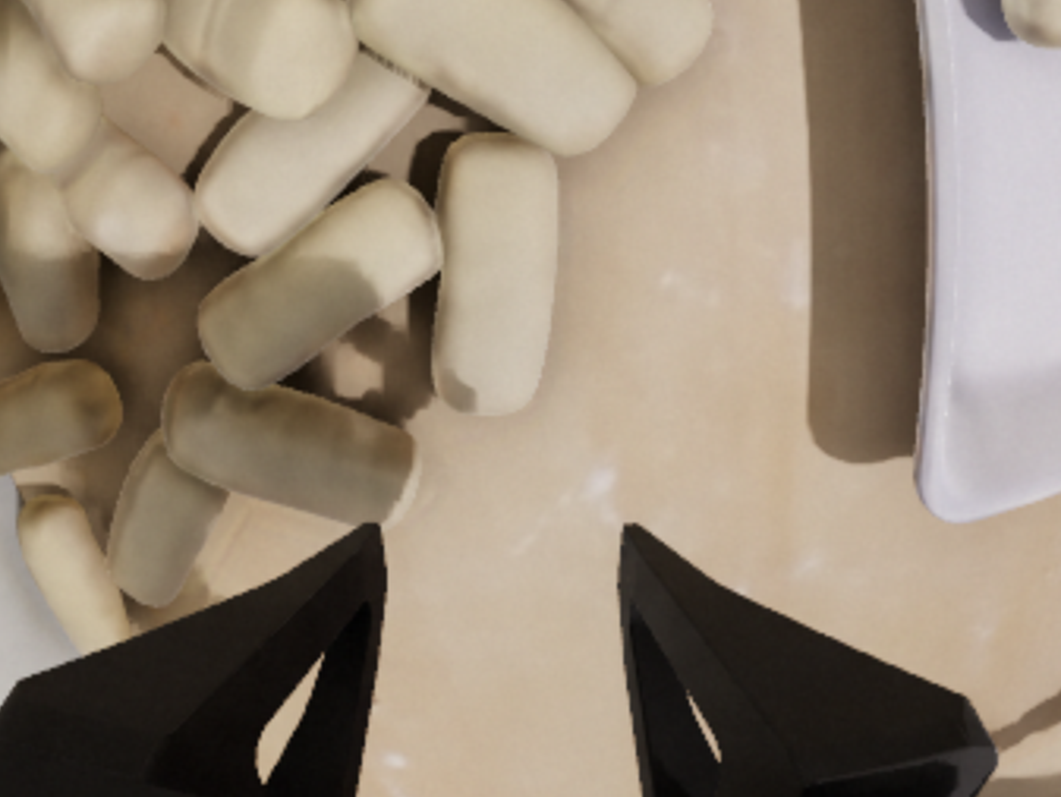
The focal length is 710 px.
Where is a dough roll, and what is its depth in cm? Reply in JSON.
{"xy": [514, 250], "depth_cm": 15.0}
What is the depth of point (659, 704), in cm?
9.5
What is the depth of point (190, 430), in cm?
16.3
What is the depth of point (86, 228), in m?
0.147
